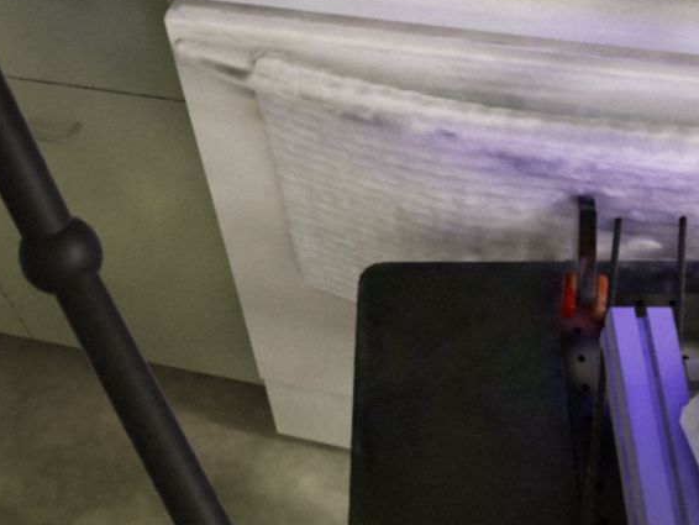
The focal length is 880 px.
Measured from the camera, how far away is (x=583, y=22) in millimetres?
670

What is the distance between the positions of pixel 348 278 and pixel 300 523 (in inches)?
22.68

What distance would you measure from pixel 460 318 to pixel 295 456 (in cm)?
80.6

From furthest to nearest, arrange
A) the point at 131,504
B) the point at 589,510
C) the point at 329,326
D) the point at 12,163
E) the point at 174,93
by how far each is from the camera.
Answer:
1. the point at 131,504
2. the point at 329,326
3. the point at 174,93
4. the point at 589,510
5. the point at 12,163

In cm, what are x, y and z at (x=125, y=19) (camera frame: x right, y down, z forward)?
(-21.9, -23.8, 86.1)

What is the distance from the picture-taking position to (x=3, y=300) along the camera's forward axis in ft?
4.630

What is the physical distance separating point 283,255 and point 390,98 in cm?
33.3

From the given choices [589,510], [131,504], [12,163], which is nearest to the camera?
[12,163]

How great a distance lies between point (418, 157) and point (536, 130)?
0.345 ft

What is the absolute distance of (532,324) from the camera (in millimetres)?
707

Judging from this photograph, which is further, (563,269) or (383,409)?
(563,269)

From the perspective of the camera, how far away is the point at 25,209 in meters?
0.477

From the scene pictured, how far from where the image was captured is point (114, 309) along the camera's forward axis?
19.67 inches

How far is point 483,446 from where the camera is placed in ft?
2.116

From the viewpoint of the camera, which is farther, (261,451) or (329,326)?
(261,451)

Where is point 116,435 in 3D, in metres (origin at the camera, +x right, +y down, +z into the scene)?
(-0.393, 0.292, 1.491)

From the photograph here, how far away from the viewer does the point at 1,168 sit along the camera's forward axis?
1.525 feet

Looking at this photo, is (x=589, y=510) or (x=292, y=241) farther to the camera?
(x=292, y=241)

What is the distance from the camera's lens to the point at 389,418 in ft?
2.177

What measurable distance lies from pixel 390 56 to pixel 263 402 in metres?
0.906

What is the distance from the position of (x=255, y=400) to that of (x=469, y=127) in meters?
0.931

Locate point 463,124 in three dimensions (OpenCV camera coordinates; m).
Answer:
(0.090, -0.108, 0.692)

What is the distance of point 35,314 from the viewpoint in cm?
142.2
